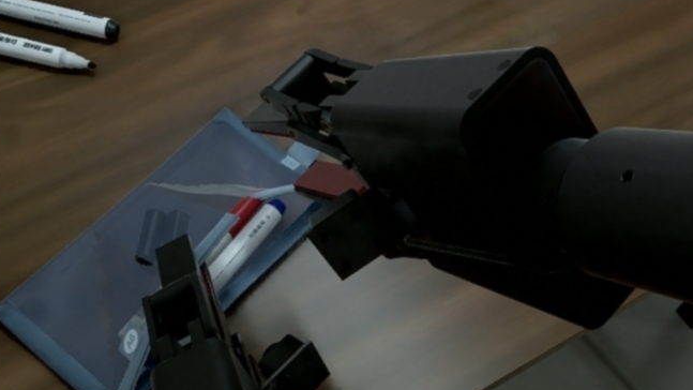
Query: How far back from the lens is the blue-capped white marker located at (240, 246)? (Unit: millimetres) Leave out the unit.
Result: 586
Query: If I'm looking through this camera, how far away is the surface at (621, 188)? (Unit: millimetres) Leave out the unit.
Result: 231
Query: Distance of the surface at (386, 215) from the lens? (Unit: millimetres) Leave out the unit.
Result: 343
Query: Please estimate how far the surface at (350, 326) lies from the surface at (53, 107). (Unit: millimetres) Leave out the unit.
Result: 295
Query: Based on this photo, what's the distance between the surface at (249, 126) and the blue-capped white marker located at (240, 246)? (Unit: millimetres) Leave out the unit.
Result: 145
Query: Looking at this photo, what's the depth of the surface at (72, 19)? (Unit: millimetres) Leave out the unit.
Result: 692
Query: Between the surface at (249, 126) and the surface at (350, 326), which is nearer the lens?
Result: surface at (249, 126)
Query: Which is the more distant of the surface at (53, 107) and the surface at (333, 363)?
Result: surface at (53, 107)
